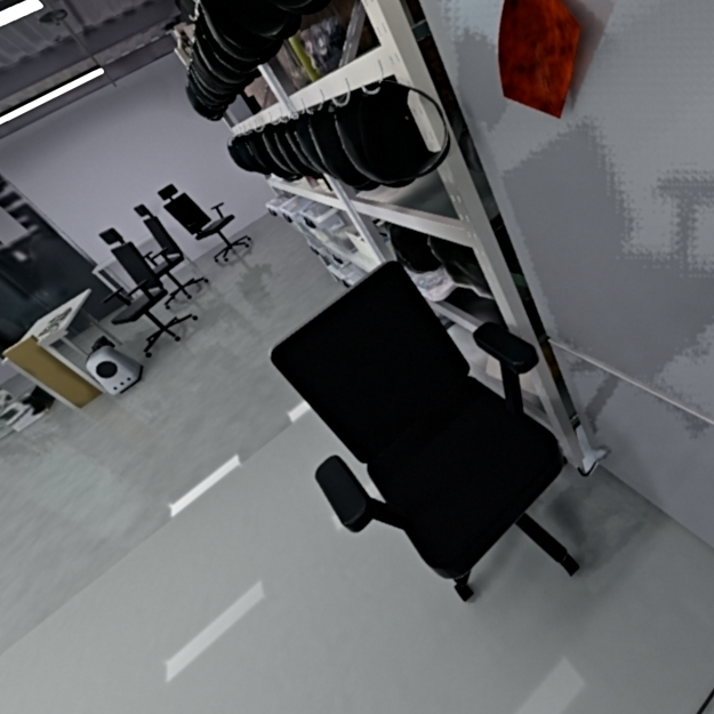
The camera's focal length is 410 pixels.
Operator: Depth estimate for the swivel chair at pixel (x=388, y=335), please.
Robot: It's roughly 118.0 cm from the lens.
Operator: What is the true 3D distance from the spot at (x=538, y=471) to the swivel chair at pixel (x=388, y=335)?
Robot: 54.0 cm or so.
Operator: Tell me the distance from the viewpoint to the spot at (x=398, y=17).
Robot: The spot at (x=398, y=17) sits about 66.6 cm away.
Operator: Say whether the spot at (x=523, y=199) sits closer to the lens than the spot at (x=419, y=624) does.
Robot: Yep.
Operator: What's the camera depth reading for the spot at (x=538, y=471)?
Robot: Close to 103.0 cm.
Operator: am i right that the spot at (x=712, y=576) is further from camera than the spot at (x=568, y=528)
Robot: Nope.
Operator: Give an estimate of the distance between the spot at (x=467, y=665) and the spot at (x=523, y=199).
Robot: Somewhere around 134.1 cm.
